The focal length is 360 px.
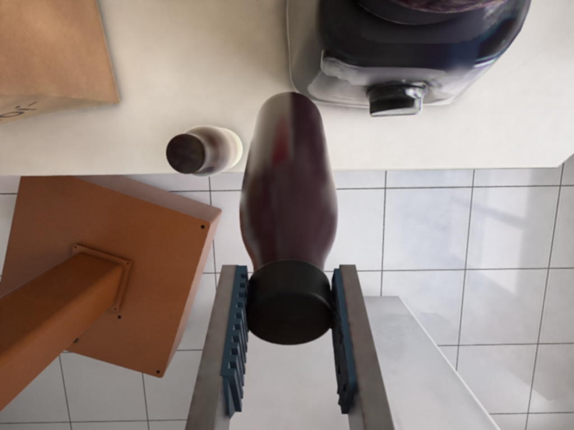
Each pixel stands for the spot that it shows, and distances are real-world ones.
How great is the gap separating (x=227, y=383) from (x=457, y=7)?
250 millimetres

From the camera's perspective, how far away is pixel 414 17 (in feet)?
0.920

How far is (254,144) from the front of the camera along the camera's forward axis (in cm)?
20.2

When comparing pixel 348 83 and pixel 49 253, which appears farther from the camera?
pixel 49 253

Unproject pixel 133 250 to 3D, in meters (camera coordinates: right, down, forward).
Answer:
(-0.466, 0.108, 1.079)

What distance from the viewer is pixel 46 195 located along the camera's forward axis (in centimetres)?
104.2

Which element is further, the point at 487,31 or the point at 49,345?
the point at 49,345

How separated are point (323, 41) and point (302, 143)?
17.0cm

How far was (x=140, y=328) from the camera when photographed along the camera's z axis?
1.134 m

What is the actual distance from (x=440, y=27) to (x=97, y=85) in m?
0.350

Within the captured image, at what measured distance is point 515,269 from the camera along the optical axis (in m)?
1.381

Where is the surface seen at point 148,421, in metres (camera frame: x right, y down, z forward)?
(-0.590, 0.880, 1.514)

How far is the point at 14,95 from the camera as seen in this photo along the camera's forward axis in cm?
27.9

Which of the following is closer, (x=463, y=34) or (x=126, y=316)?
(x=463, y=34)

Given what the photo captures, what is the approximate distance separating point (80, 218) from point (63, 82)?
0.833 metres

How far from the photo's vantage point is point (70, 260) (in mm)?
1000

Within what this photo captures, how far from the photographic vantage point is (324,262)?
0.478 feet
